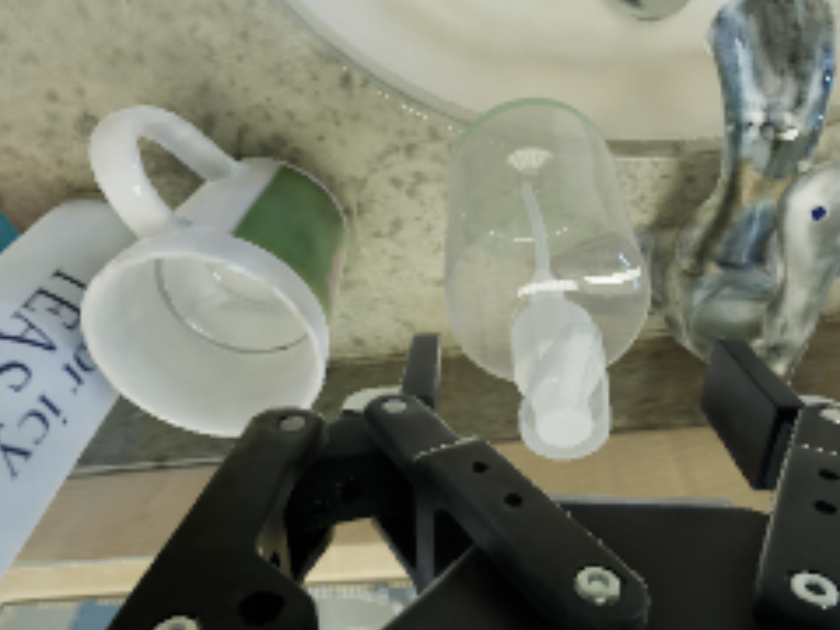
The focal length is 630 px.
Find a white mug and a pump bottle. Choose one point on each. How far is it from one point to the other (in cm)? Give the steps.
White mug: at (190, 351), depth ≈ 29.2 cm
Pump bottle: at (544, 316), depth ≈ 19.6 cm
Offset in the image plane ≈ 15.1 cm
Depth offset = 29.2 − 19.6 = 9.6 cm
Total distance = √(offset in the image plane² + depth offset²) = √(15.1² + 9.6²) = 17.9 cm
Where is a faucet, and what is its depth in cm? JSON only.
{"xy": [792, 302], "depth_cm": 21.5}
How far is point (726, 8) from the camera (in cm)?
21.6
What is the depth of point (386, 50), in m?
0.313
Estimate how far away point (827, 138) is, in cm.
29.4
